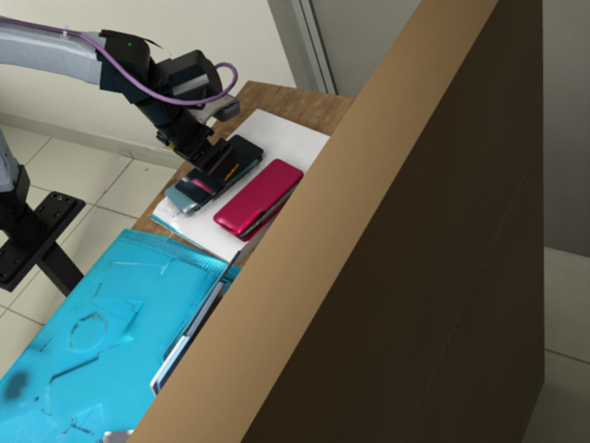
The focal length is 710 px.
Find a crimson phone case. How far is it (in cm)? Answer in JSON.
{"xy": [276, 179], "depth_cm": 115.2}
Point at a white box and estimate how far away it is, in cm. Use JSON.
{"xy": [153, 382], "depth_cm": 84.8}
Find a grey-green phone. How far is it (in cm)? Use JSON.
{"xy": [177, 199], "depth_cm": 120.3}
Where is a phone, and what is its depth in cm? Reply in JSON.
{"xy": [215, 197], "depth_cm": 119.3}
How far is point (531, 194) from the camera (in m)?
1.170
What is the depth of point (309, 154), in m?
1.209
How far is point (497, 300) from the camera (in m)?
1.140
